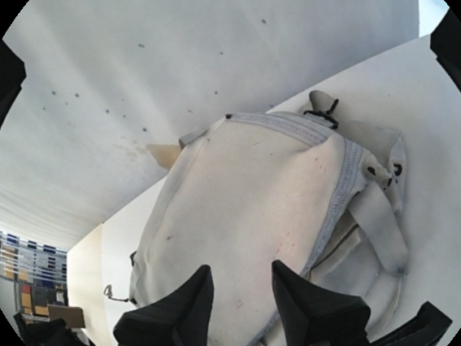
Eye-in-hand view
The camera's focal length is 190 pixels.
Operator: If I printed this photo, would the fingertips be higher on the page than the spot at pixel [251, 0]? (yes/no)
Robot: No.
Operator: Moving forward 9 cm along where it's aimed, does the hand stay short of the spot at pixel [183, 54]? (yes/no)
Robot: yes
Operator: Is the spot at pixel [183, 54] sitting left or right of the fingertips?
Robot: Should be left.
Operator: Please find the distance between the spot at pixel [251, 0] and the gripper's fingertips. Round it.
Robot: My estimate: 35 cm.
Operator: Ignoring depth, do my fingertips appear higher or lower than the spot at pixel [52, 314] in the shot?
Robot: In the shot, the fingertips appear higher than the spot at pixel [52, 314].
